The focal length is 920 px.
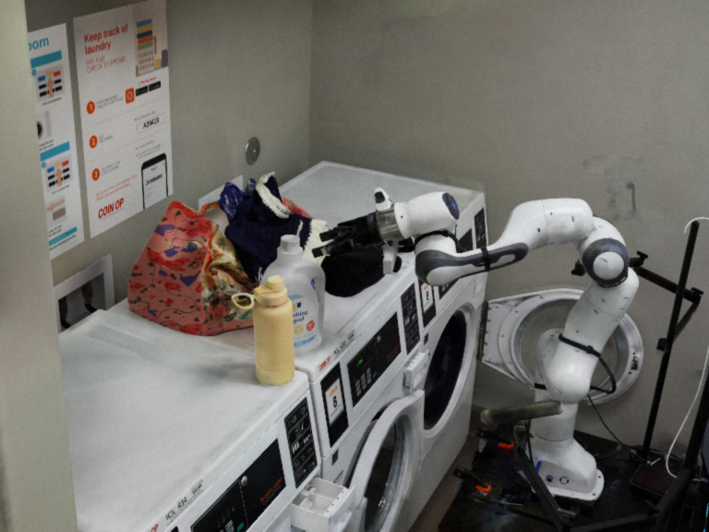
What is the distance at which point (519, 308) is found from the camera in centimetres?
347.1

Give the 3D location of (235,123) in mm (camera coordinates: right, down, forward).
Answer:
(-411, -494, 3178)

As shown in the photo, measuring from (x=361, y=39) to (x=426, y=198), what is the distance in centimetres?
157.2

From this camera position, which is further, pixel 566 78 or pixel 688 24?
pixel 566 78

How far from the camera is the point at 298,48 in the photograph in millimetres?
3493

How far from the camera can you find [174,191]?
2.91 meters

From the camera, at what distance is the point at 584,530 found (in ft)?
5.64

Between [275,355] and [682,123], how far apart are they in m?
1.75

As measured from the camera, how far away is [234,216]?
2.35 metres

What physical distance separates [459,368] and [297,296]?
1450 millimetres

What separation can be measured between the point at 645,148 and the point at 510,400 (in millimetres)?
1203

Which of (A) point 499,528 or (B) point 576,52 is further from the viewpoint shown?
(B) point 576,52

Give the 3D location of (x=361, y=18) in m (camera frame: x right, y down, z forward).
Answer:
(0.026, -0.932, 3.449)

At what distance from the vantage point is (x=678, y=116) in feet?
10.10

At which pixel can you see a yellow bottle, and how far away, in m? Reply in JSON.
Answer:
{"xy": [271, 336], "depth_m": 2.087}

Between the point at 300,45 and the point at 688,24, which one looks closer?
the point at 688,24

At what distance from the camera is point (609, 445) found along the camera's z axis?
8.650 feet

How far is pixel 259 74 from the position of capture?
3.26 metres
